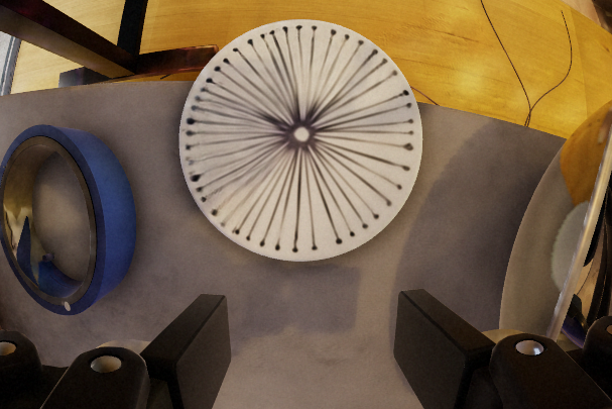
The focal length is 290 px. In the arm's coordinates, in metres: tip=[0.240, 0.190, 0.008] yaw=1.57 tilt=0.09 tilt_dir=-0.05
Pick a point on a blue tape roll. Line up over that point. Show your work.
Blue tape roll: at (51, 292)
Going straight down, the gripper lands at: (307, 266)
Offset right in the image ≈ -0.132 m
Offset up in the image ≈ -0.019 m
Image right, in the arm's axes = (cos(yaw), sin(yaw)) = (cos(1.57), sin(1.57)) = (0.001, 1.000)
Image up, in the arm's axes = (-sin(yaw), cos(yaw)) = (-1.000, 0.001)
Move = offset right × image right + offset up × image up = -0.132 × (0.001, 1.000) + (-0.019) × (-1.000, 0.001) = (0.019, -0.132) m
Target = tip + move = (0.240, 0.190) + (0.019, -0.132) = (0.259, 0.058) m
Distance to move = √(0.019² + (-0.132)²) = 0.133 m
Already lined up (within 0.02 m)? 0.133 ≥ 0.02, so no
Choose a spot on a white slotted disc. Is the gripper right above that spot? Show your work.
White slotted disc: at (307, 128)
Going straight down, the gripper lands at: (307, 266)
Offset right in the image ≈ 0.000 m
Offset up in the image ≈ 0.058 m
Image right, in the arm's axes = (cos(yaw), sin(yaw)) = (cos(1.57), sin(1.57)) = (0.001, 1.000)
Image up, in the arm's axes = (-sin(yaw), cos(yaw)) = (-1.000, 0.001)
Move = offset right × image right + offset up × image up = 0.000 × (0.001, 1.000) + 0.058 × (-1.000, 0.001) = (-0.058, 0.000) m
Target = tip + move = (0.240, 0.190) + (-0.058, 0.000) = (0.182, 0.190) m
Distance to move = √((-0.058)² + 0.000²) = 0.058 m
Lined up (within 0.02 m)? 0.058 ≥ 0.02, so no
